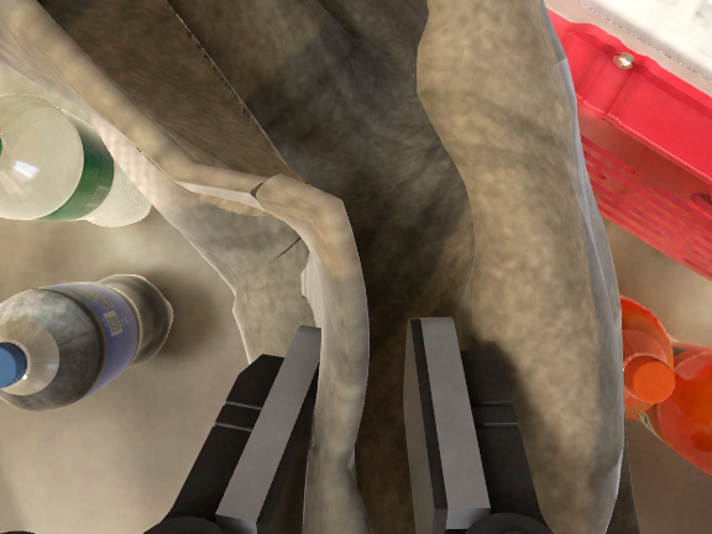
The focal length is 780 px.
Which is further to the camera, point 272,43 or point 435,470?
point 272,43

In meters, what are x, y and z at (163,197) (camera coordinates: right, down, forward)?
(-0.034, -0.012, 0.139)

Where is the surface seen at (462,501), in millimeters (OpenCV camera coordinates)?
(13, 28, 93)

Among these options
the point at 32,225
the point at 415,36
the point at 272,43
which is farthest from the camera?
the point at 32,225

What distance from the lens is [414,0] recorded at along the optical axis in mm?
171

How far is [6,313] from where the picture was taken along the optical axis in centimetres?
55.6

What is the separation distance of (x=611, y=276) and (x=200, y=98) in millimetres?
115

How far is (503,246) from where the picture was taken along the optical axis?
0.417 feet

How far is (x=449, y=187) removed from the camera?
16.4 cm

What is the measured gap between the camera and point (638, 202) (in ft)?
1.991

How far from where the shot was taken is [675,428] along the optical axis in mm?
615

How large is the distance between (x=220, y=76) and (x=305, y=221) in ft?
0.199

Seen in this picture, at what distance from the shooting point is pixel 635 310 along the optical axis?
57.9cm

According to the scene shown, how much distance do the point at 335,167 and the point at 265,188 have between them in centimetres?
9.3

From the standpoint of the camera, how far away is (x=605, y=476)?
13.4cm

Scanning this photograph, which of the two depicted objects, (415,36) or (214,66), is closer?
(214,66)

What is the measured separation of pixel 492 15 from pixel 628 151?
1.301 feet
